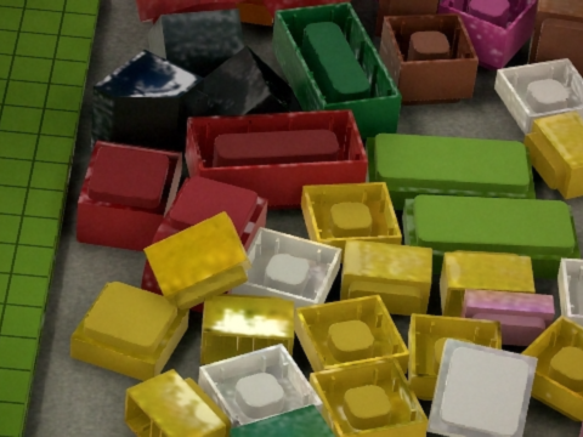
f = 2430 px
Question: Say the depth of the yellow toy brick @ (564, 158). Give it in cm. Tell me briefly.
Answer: It's about 93.5 centimeters away.

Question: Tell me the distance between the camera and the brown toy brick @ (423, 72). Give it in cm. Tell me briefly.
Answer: Approximately 96.5 centimeters.

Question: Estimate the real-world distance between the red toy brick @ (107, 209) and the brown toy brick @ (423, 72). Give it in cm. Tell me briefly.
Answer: Best guess: 15.3 centimeters.

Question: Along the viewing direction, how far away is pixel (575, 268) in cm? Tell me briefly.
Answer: Around 89.5 centimeters.

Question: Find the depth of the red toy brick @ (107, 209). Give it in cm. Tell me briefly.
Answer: The camera is 88.6 centimeters from the red toy brick @ (107, 209).

